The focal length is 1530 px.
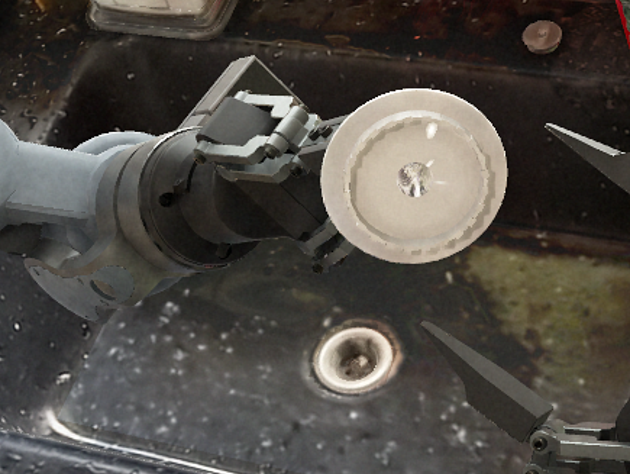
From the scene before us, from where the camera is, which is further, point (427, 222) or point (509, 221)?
point (509, 221)

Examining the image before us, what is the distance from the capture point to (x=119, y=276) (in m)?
0.789

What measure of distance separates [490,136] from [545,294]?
50.4 cm

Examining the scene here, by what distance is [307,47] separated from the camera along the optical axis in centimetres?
112.3

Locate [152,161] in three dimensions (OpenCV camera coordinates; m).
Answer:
(-0.081, -0.038, 0.762)

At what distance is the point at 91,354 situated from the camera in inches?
44.15

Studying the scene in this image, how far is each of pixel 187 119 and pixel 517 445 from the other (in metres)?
0.336

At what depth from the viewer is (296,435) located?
104.7 cm

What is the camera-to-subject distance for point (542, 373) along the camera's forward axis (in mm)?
1038

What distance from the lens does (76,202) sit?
82.0 centimetres

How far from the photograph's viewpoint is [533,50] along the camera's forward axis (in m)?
1.063

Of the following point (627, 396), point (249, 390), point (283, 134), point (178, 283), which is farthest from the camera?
point (178, 283)

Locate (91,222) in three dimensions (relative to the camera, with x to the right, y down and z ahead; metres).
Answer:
(-0.120, -0.008, 0.821)

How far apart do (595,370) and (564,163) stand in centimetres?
15.3

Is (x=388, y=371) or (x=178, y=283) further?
(x=178, y=283)

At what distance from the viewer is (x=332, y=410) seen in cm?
105.5

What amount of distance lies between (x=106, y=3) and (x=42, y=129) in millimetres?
111
